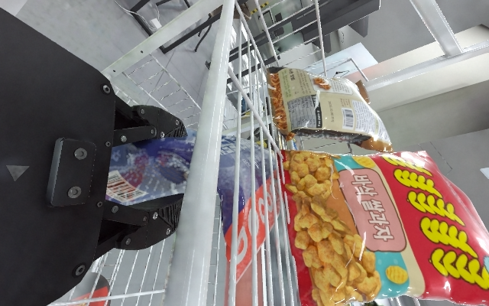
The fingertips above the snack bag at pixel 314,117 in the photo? no
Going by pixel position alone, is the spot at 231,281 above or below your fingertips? below
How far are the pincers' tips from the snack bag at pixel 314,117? 17.6 cm
